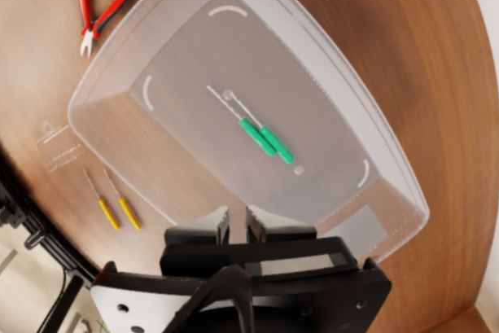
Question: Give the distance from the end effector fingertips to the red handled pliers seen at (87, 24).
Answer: Around 25.2 centimeters, I'd say.

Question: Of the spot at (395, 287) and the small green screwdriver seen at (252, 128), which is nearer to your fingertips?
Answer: I'd say the small green screwdriver seen at (252, 128).

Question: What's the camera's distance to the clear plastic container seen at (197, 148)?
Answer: About 28.7 centimeters from the camera.

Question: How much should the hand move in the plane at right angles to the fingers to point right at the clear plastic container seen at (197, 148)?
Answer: Move the gripper 4.3 centimeters to the left and 0.9 centimeters up.

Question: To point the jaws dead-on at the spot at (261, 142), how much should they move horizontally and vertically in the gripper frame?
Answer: Aligning the claw with the spot at (261, 142) in the gripper's frame takes 2.8 centimeters to the right and 2.0 centimeters up.

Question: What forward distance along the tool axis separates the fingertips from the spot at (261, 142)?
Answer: 11.3 centimeters or so.

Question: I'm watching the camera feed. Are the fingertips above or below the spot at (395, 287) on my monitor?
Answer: The fingertips appear above the spot at (395, 287) in the image.

